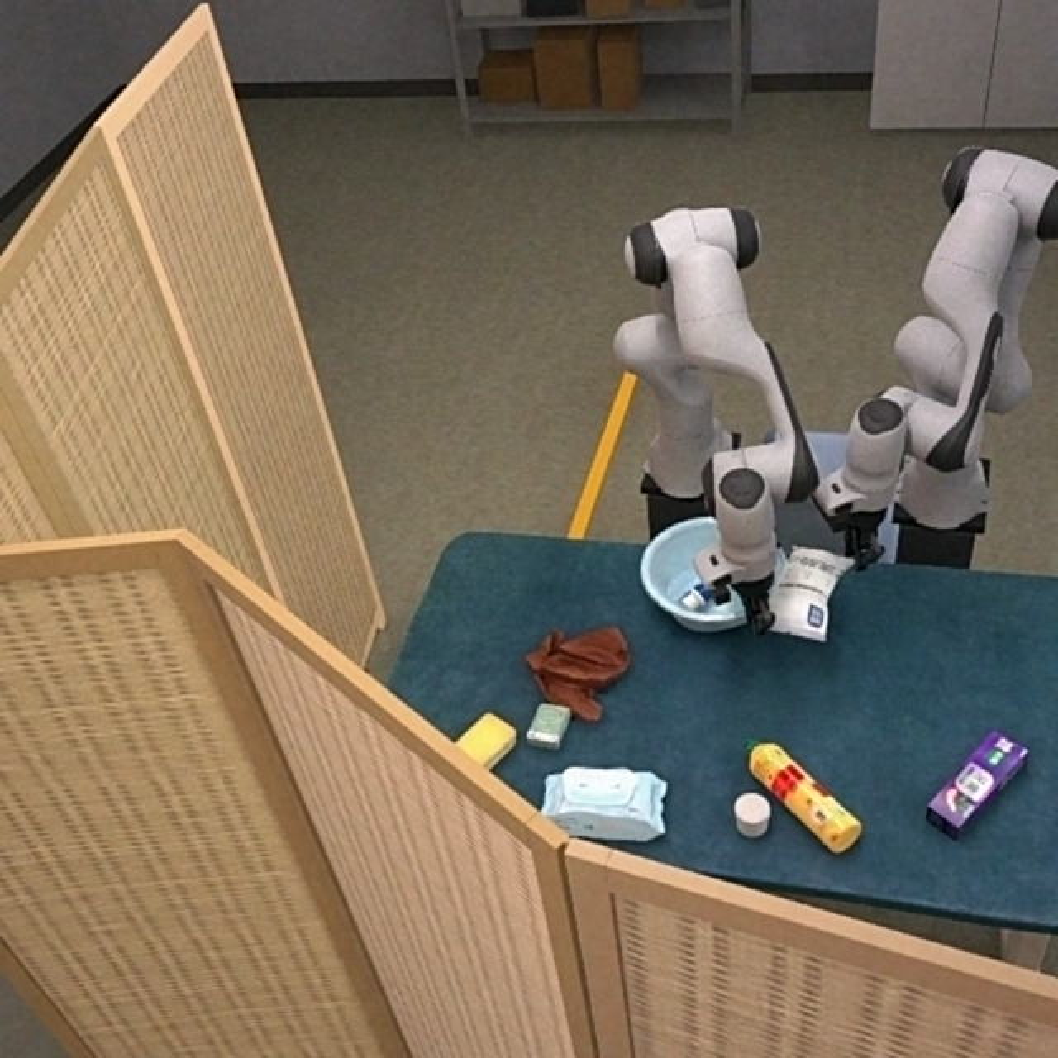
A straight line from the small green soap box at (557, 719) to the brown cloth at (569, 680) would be 0.3 ft long.
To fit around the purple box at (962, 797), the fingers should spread 0.2 ft.
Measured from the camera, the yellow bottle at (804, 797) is 6.2 ft away.
